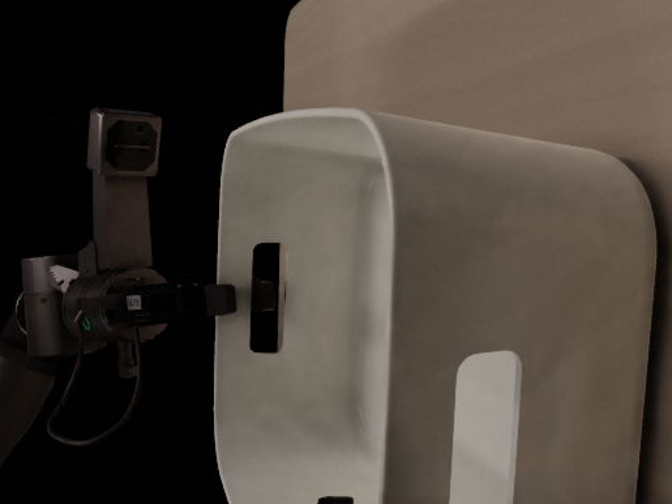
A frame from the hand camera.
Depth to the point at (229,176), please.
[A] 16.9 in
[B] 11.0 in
A
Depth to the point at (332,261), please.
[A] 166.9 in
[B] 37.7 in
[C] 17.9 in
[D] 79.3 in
C
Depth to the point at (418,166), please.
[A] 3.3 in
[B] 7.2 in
B
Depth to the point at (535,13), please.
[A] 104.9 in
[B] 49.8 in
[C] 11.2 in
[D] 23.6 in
C
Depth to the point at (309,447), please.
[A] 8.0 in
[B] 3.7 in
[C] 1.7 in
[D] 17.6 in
D
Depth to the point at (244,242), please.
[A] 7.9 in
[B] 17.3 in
B
